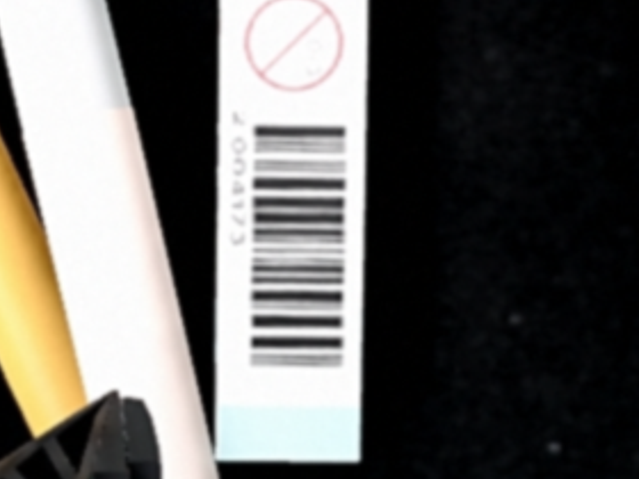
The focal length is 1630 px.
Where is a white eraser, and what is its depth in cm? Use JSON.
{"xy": [320, 122], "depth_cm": 16.7}
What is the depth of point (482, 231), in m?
0.183
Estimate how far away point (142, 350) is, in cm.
16.4
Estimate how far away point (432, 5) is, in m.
0.182
